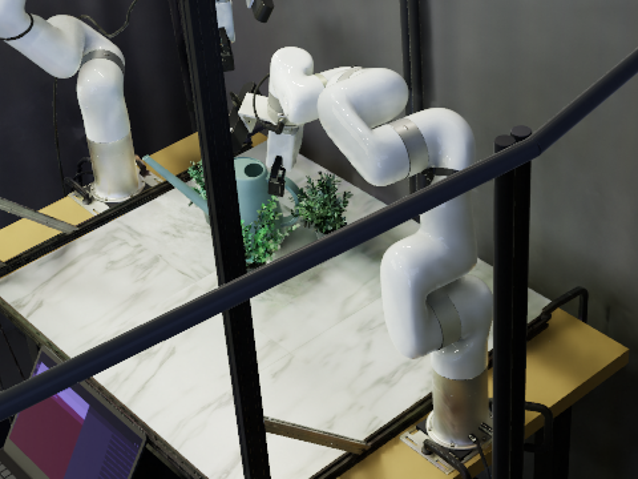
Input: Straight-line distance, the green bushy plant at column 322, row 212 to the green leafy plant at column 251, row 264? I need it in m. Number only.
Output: 0.18
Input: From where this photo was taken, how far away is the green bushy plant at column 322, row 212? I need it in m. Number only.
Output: 2.79
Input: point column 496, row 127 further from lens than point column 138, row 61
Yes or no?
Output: no
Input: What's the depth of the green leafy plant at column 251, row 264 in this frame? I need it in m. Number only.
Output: 2.77
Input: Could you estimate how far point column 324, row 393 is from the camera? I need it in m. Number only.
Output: 2.52
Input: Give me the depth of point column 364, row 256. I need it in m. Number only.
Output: 2.84
